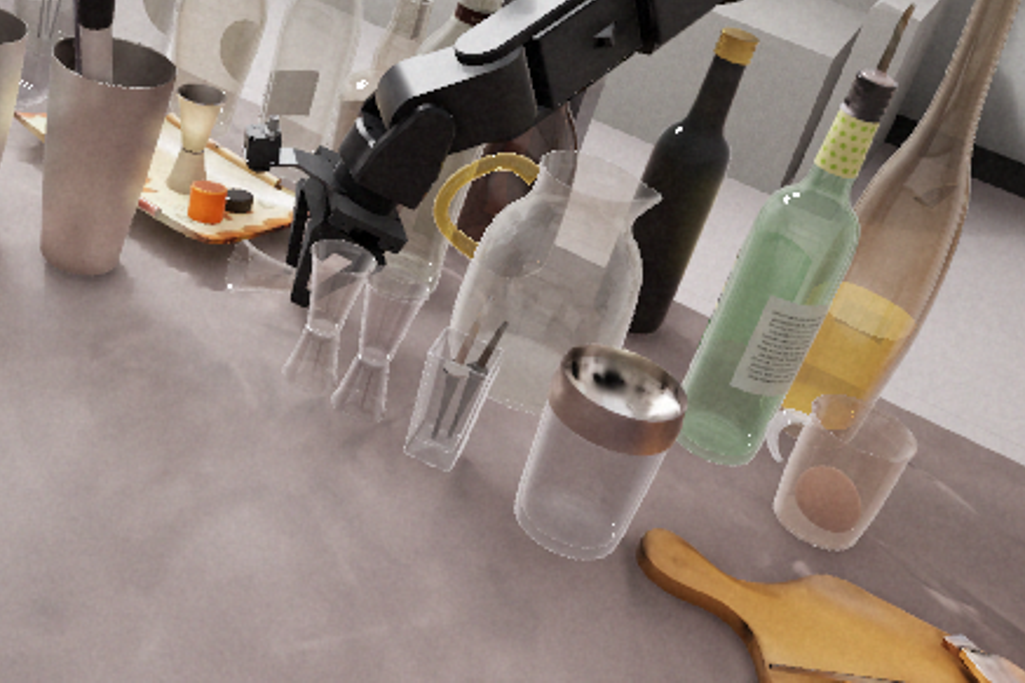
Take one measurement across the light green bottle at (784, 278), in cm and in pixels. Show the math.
Real size ≈ 30.7 cm
Endpoints: (700, 457), (877, 83)
Size in the image = √((877 - 700)² + (457 - 83)²) = 414 px
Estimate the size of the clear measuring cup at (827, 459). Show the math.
Real size ≈ 10.9 cm
Endpoints: (784, 525), (867, 401)
Size in the image = √((867 - 784)² + (525 - 401)²) = 149 px
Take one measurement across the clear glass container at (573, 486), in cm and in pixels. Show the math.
Real size ≈ 7.7 cm
Endpoints: (525, 465), (635, 513)
Size in the image = √((635 - 525)² + (513 - 465)²) = 120 px
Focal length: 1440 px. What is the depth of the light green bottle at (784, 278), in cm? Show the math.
Distance from the camera = focal length · real size / size in the image = 1440 · 30.7 / 414 = 106.8 cm
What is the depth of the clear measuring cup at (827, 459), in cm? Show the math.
Distance from the camera = focal length · real size / size in the image = 1440 · 10.9 / 149 = 105.3 cm
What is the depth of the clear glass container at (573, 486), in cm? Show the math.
Distance from the camera = focal length · real size / size in the image = 1440 · 7.7 / 120 = 92.4 cm
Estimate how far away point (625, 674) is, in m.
0.872
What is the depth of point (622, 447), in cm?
90.1
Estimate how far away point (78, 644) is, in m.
0.789
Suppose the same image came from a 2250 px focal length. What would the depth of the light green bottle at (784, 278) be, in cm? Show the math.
Distance from the camera = focal length · real size / size in the image = 2250 · 30.7 / 414 = 166.8 cm
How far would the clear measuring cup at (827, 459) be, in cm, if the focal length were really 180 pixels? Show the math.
Distance from the camera = focal length · real size / size in the image = 180 · 10.9 / 149 = 13.2 cm
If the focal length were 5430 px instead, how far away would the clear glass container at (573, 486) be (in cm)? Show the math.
Distance from the camera = focal length · real size / size in the image = 5430 · 7.7 / 120 = 348.4 cm
